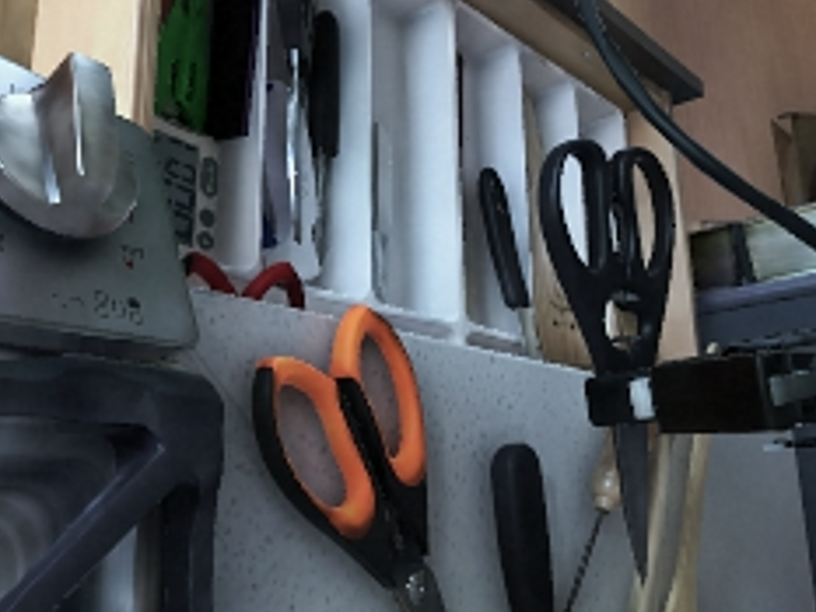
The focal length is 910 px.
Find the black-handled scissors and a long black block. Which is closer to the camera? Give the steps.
Black-handled scissors: at (597, 288), depth ~ 39.9 cm
Long black block: at (239, 68), depth ~ 55.5 cm
Comparison: 39.9 < 55.5
Closer to the camera: black-handled scissors
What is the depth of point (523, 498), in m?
0.458
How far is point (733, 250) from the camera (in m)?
0.936
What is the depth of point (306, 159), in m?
0.603
